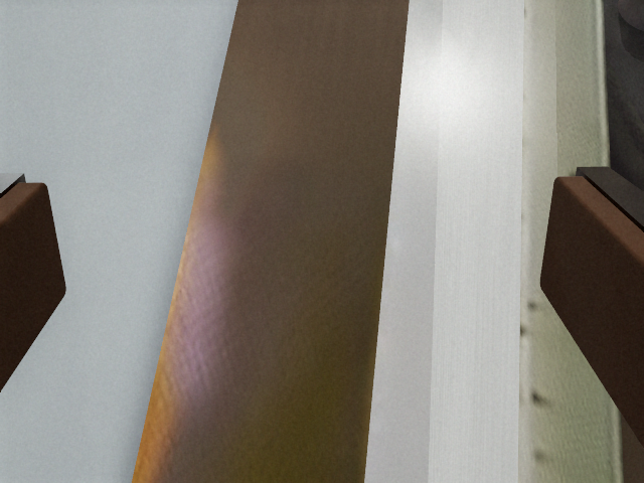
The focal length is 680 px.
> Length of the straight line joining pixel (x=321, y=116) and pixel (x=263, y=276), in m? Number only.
0.04
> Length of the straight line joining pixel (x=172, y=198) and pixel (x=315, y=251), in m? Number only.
0.05
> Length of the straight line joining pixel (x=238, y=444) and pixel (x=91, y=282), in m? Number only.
0.06
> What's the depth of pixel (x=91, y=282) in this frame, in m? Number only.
0.15
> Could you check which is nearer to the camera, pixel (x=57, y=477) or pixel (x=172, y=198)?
pixel (x=57, y=477)
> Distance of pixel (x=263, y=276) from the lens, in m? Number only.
0.12
